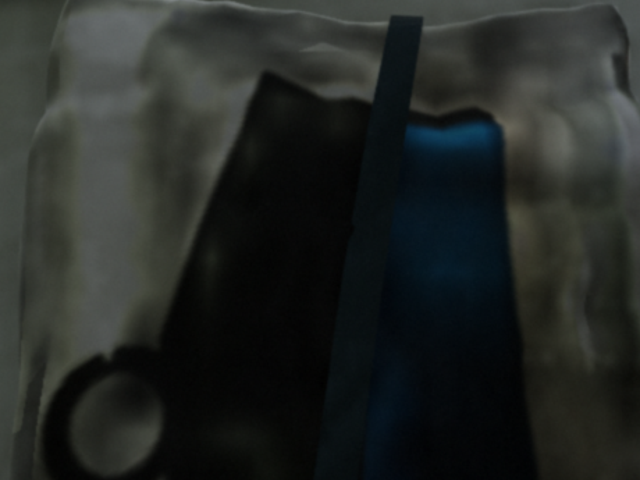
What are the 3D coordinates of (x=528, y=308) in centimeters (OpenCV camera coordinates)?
(2.4, 0.8, 10.6)

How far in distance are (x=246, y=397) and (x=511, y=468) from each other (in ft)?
0.102

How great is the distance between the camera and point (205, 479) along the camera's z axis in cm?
9.7

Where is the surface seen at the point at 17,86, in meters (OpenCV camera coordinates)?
(-0.065, -0.033, 0.189)

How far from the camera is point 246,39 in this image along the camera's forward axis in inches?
4.85

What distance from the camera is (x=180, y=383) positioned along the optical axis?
0.326ft

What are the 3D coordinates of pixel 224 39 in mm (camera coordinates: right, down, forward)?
(-13, -28, 123)

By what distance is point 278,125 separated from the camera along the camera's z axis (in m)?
0.114

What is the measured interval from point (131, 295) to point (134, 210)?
0.011m

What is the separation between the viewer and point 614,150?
112 millimetres

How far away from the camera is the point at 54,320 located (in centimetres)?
10.0

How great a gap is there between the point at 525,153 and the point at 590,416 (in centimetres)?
3.3

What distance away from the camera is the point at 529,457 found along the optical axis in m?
0.103

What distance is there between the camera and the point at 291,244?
0.342 feet

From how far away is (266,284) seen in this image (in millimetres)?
103

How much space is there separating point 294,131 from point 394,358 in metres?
0.032
